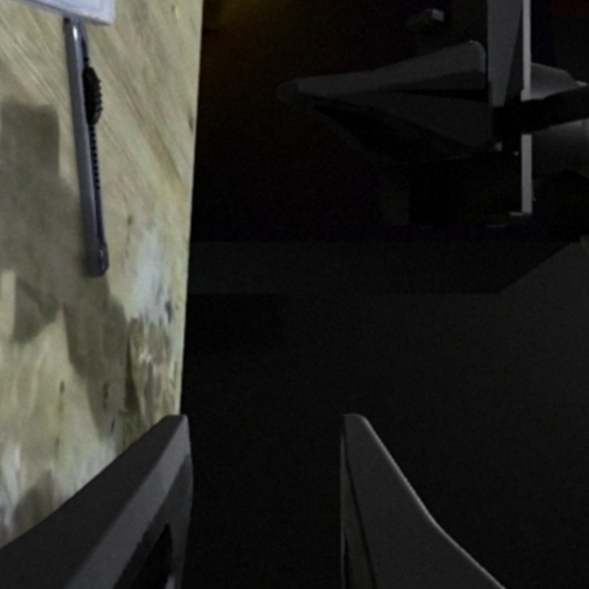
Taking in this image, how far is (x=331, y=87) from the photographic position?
26.9 centimetres

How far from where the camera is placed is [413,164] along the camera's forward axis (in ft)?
1.072

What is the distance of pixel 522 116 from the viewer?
297 millimetres

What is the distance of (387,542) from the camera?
70mm

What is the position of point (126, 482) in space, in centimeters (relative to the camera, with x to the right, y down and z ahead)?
(-1.8, 2.0, 8.4)

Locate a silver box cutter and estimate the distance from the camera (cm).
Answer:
(88, 175), 42.7 cm

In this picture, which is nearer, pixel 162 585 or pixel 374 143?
pixel 162 585

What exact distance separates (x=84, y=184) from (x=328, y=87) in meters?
0.210

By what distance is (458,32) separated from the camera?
294 mm

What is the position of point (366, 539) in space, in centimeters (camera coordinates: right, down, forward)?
(0.7, 2.2, 7.1)

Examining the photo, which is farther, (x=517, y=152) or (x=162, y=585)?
(x=517, y=152)

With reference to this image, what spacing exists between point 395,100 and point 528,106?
0.064m

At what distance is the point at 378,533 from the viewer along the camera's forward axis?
7.2 centimetres

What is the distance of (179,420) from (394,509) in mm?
38

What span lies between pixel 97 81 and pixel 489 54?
0.233 m

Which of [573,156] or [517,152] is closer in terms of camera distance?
[517,152]

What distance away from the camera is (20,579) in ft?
0.215

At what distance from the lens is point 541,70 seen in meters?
0.320
